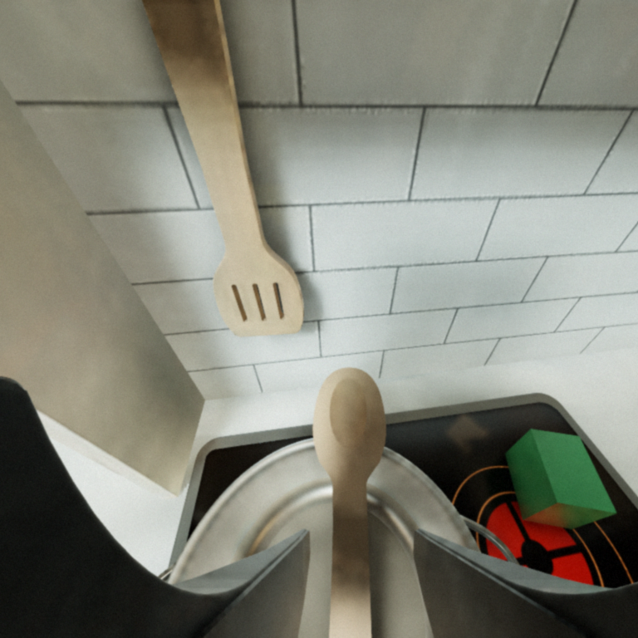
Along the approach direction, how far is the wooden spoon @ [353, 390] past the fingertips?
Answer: About 4.8 centimeters.
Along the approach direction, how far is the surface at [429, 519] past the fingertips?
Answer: About 2.9 centimeters.
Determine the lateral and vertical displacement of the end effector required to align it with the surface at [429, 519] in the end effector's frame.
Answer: Right: 3.5 centimeters; down: 2.2 centimeters.
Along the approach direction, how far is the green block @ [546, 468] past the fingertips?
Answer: About 4.2 centimeters.
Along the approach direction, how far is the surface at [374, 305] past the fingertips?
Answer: About 9.1 centimeters.
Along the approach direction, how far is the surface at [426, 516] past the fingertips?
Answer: About 3.1 centimeters.
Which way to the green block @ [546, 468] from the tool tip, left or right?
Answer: Right!
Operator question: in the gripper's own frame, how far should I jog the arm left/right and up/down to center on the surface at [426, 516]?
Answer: Right: 3.4 centimeters; down: 2.2 centimeters.
